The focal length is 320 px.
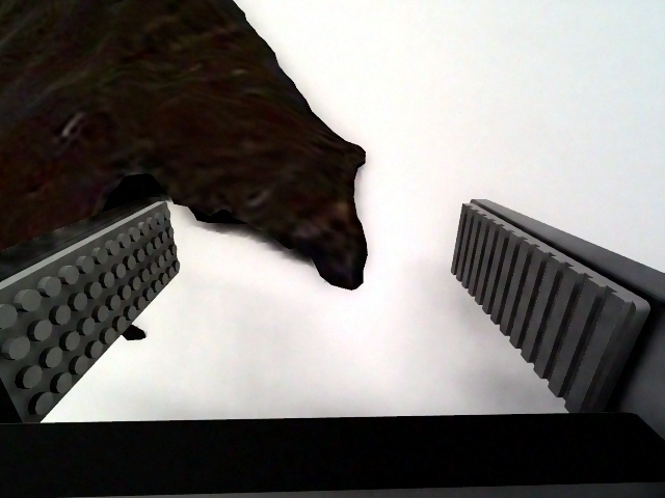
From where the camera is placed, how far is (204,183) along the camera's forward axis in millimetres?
136

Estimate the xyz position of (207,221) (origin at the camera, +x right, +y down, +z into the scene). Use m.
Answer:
(-0.059, -0.013, 0.150)

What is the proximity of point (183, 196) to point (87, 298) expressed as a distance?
85mm

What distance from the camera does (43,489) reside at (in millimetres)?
19

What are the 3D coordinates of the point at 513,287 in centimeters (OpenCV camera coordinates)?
(3.8, 0.8, 6.6)

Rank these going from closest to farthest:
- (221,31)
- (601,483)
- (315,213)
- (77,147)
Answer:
(601,483)
(315,213)
(77,147)
(221,31)

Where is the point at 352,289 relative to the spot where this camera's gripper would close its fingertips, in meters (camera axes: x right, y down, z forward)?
(0.013, 0.025, 0.023)

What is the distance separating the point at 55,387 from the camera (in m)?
0.050

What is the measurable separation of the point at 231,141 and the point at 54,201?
83 millimetres

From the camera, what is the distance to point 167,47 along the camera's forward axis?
6.71 inches

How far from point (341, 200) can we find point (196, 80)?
93 millimetres

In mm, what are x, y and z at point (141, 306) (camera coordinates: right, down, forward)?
(-44, 13, 74)

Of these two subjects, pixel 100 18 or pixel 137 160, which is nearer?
pixel 137 160

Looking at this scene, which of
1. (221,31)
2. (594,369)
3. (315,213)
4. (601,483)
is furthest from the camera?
(221,31)

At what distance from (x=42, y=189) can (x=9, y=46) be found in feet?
0.407

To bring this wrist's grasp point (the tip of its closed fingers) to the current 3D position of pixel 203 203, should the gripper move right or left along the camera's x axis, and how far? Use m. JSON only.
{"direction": "left", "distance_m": 0.049}

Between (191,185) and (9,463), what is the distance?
12.9cm

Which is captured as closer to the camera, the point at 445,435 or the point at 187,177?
the point at 445,435

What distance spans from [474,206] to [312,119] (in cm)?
9.3

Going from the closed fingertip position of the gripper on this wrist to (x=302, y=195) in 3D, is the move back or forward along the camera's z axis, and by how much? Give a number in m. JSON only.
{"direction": "forward", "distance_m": 0.023}

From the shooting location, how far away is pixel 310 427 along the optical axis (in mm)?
23

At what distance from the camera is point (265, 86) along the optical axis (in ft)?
0.487

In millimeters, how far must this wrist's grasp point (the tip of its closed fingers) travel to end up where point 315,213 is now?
23

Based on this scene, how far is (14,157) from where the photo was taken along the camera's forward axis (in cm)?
14.9

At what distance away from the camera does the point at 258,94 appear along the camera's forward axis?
0.145m

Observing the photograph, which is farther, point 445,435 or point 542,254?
point 542,254

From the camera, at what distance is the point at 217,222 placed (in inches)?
5.88
